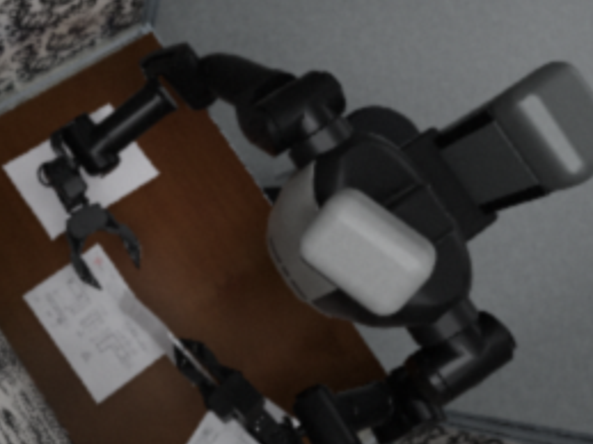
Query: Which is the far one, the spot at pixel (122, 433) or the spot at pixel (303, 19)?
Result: the spot at pixel (303, 19)
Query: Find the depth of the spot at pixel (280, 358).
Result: 1.45 m
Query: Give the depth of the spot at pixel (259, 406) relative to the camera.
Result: 0.98 m
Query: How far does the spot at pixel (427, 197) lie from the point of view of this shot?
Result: 0.84 m
